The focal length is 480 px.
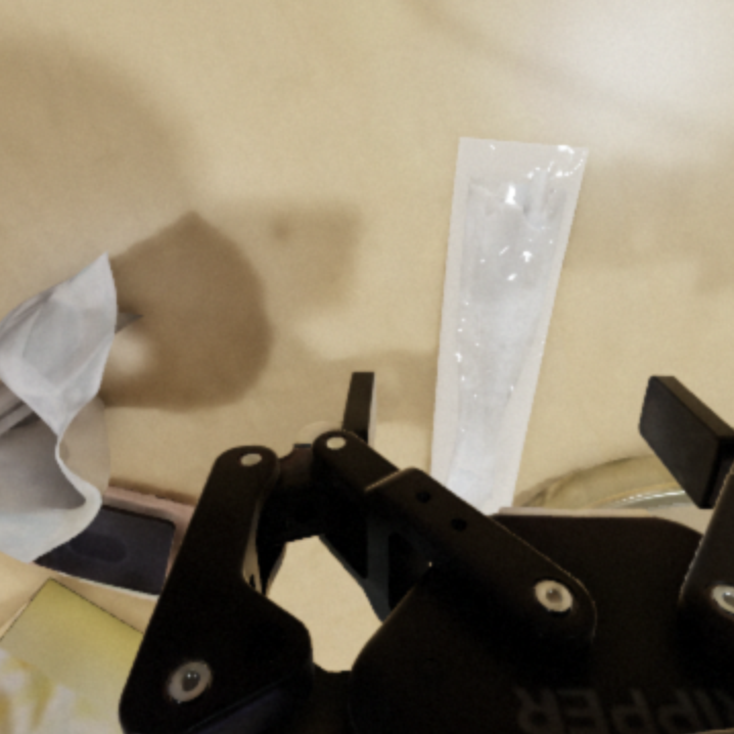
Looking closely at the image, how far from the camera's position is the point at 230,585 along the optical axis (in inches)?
3.15

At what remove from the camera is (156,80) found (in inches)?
7.47

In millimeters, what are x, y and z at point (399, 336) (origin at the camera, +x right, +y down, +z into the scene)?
(17, -18, 230)

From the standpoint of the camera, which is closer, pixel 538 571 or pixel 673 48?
pixel 538 571

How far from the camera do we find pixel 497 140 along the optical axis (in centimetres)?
19.0

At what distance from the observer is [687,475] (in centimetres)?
12.9

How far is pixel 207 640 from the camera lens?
0.236ft

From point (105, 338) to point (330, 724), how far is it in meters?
0.155

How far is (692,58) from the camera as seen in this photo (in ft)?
0.564

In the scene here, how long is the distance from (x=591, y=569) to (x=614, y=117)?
180 mm

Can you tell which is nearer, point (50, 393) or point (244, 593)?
point (244, 593)

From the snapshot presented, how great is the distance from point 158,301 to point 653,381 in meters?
0.208

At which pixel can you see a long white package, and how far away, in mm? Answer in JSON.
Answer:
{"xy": [477, 352], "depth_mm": 215}

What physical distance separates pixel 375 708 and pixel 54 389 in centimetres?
17.3

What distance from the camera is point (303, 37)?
0.179 meters

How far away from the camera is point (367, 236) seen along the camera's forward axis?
210 mm

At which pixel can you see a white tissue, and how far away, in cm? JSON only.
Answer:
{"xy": [25, 483], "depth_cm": 19.8}

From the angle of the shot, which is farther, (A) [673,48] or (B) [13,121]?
(B) [13,121]

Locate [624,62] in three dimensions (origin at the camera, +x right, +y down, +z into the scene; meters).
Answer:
(0.101, -0.120, 0.174)
